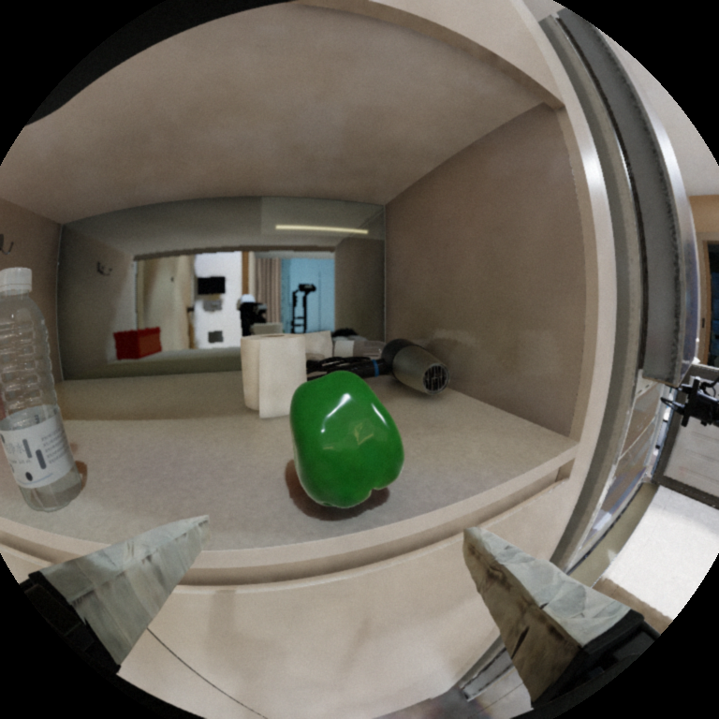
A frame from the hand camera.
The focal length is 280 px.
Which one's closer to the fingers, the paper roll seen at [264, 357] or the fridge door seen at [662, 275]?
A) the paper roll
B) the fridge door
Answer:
A) the paper roll
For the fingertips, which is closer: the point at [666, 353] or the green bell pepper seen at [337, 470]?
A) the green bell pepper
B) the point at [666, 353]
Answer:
A) the green bell pepper
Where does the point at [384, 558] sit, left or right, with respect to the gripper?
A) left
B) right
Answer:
B) right
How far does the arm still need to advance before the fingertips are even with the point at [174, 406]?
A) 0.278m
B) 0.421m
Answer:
A) 0.278m
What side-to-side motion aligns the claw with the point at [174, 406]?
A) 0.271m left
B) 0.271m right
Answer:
A) 0.271m left
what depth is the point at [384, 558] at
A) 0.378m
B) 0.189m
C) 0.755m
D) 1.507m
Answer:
B) 0.189m
